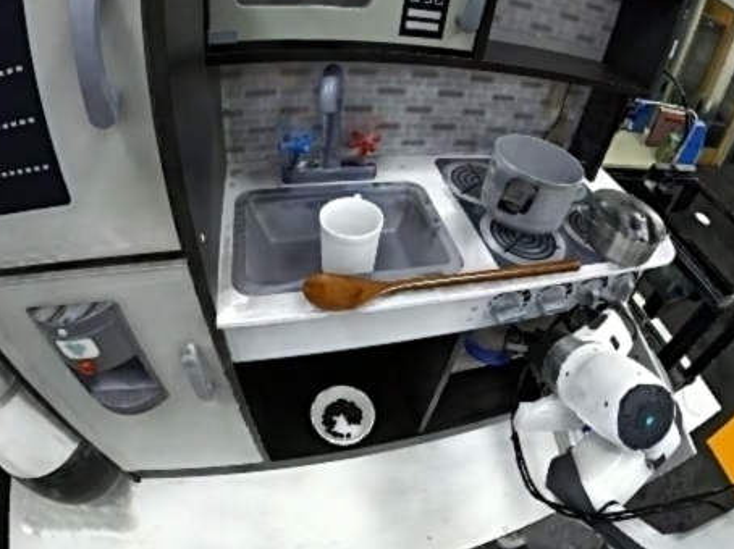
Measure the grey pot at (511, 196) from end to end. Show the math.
True size: about 11.6 cm
Opposite edges: (488, 169), (572, 202)
Size in the image = sqrt((572 - 488)^2 + (202 - 169)^2) = 90 px
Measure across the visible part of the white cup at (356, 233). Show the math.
True size: about 6.3 cm
Opposite edges: (322, 236), (379, 232)
Size in the image = sqrt((379 - 322)^2 + (236 - 232)^2) = 57 px
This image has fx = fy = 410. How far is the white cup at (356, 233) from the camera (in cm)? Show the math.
Depth = focal length * true size / size in the image = 410 * 6.3 / 57 = 45.3 cm
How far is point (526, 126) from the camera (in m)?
0.656
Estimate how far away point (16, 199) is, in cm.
21.0
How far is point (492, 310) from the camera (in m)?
0.499
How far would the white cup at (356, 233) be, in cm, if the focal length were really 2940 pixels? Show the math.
Depth = focal length * true size / size in the image = 2940 * 6.3 / 57 = 324.9 cm
